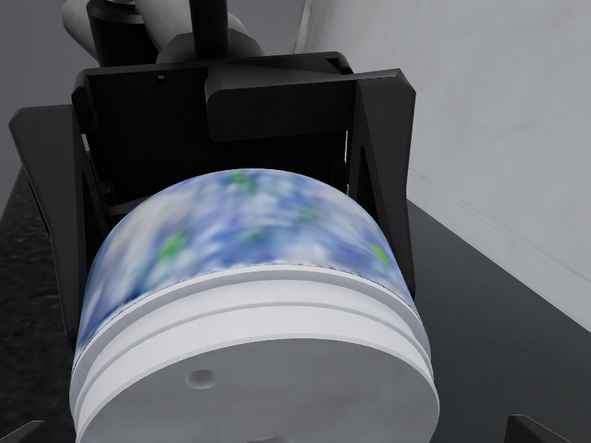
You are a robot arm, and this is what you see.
### If I drew a straight line from point 312,319 to point 214,41, how long would it be? Give it in m. No need to be exact. Just the number.
0.14

### Depth-wise, which is further back, point 392,414 or point 136,1?
point 136,1

### Estimate how far from the lens point 214,41 is. Give it in m. No need to be exact. Just the number.
0.22

### What distance separates point 312,319 from the camera? Give it in m. No need to be exact. Just the number.
0.11

### Camera-to-point 147,319 range? Give it in m. No need to be exact. Just the number.
0.11

